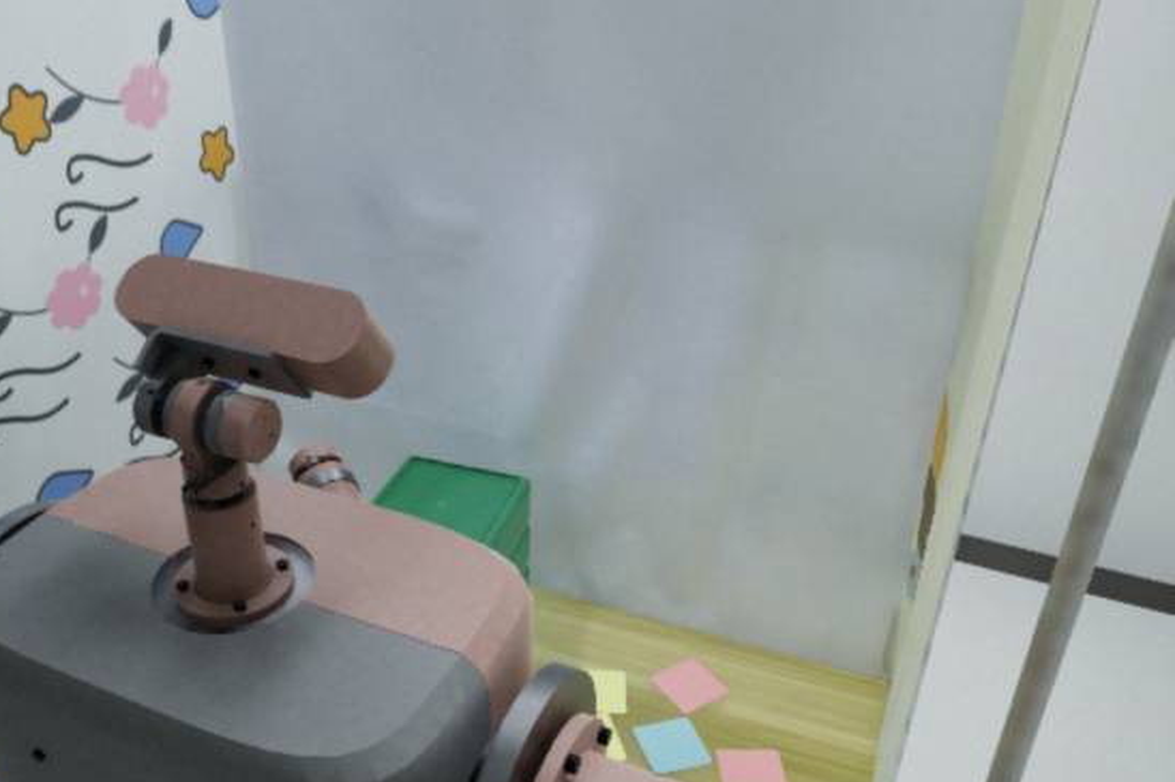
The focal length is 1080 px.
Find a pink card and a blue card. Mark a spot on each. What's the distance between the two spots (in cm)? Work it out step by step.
Pink card: pixel (685, 684), depth ≈ 142.9 cm
Blue card: pixel (680, 746), depth ≈ 133.9 cm
Gap across the image ≈ 5.8 cm
Depth gap = 142.9 - 133.9 = 9.0 cm
Total distance = √(gap across the image² + depth gap²) = √(5.8² + 9.0²) = 10.7 cm
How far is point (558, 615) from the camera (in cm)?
155.1
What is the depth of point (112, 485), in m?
0.70
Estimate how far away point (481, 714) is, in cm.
55.8
